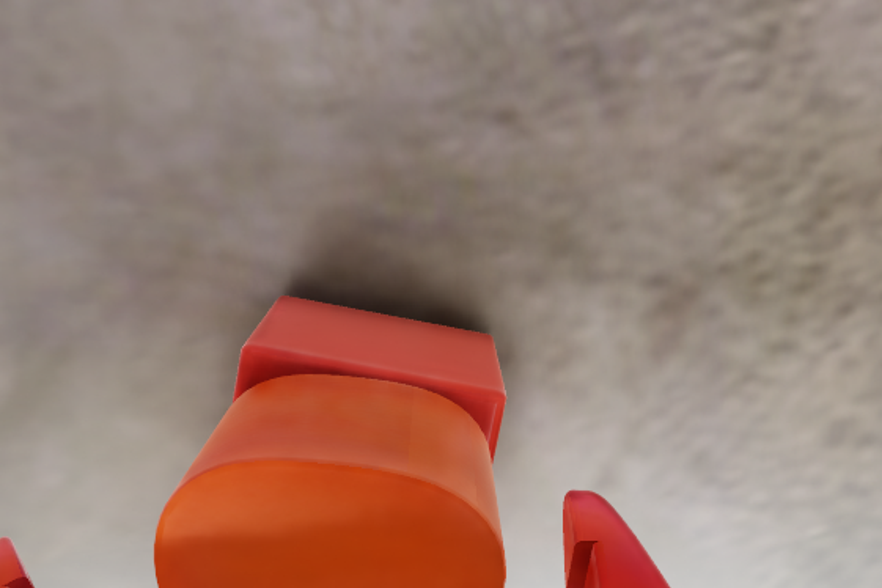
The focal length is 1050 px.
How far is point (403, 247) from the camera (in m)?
0.181
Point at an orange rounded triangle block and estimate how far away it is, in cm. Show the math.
Position in the image: (274, 529)
Endpoints: (154, 566), (505, 566)
Span in the image = 505 - 154 = 351 px
Physical span: about 3.7 cm
Depth = focal length * physical span / span in the image = 1050 * 3.7 / 351 = 11.1 cm
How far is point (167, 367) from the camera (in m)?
0.184
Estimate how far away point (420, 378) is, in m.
0.146
